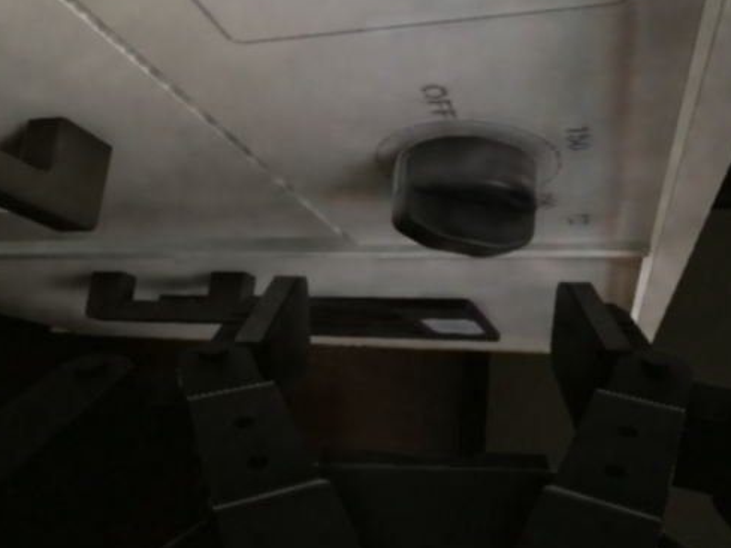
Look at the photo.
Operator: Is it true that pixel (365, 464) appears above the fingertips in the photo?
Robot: Nope
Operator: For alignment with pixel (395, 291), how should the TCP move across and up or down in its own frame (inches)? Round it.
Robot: Left 1 in, down 3 in
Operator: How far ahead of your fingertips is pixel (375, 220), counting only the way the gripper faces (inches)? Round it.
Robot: 4 in
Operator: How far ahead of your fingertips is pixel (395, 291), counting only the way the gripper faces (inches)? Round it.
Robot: 7 in
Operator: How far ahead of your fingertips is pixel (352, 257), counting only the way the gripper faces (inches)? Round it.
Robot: 5 in
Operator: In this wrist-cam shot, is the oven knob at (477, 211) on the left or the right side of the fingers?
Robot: Right
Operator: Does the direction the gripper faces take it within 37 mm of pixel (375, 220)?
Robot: Yep
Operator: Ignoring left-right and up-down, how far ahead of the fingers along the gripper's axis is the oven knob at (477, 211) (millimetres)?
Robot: 34 mm
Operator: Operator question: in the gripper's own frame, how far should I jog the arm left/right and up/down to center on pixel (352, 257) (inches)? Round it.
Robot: Left 1 in, down 1 in
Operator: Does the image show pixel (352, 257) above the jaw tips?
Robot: Yep
